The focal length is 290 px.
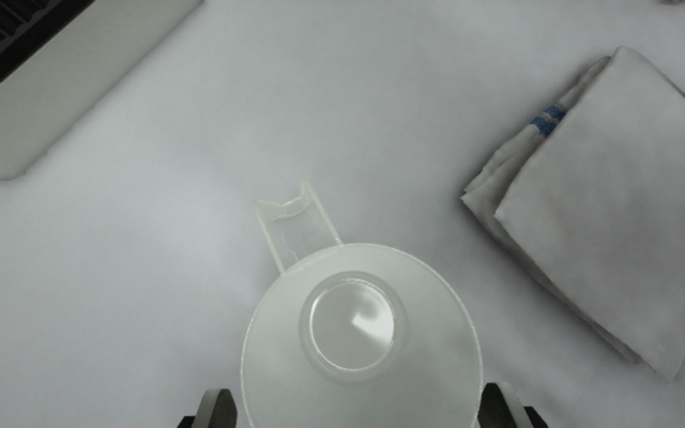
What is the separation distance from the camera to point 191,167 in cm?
20.6

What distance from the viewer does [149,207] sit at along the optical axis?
7.89 inches

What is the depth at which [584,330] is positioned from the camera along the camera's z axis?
0.18m

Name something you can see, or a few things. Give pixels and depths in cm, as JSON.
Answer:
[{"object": "clear jug", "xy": [384, 338], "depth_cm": 18.1}]

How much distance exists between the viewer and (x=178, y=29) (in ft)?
0.76

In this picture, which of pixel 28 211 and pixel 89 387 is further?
pixel 28 211

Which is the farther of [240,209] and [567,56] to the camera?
[567,56]

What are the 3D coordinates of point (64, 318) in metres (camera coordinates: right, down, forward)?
(-0.174, 0.066, 0.185)

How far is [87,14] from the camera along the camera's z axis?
18.0cm

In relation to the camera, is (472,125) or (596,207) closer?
(596,207)

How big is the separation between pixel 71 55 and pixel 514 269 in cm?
31.4

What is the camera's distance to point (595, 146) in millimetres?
182

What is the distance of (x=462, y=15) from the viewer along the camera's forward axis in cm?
23.3

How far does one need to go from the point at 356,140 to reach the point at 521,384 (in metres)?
0.19

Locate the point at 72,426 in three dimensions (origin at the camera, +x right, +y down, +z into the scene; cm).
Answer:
(-15.8, 12.4, 17.2)

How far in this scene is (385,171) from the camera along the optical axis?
0.675 ft

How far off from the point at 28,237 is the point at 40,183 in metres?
0.04

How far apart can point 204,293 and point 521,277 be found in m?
0.20
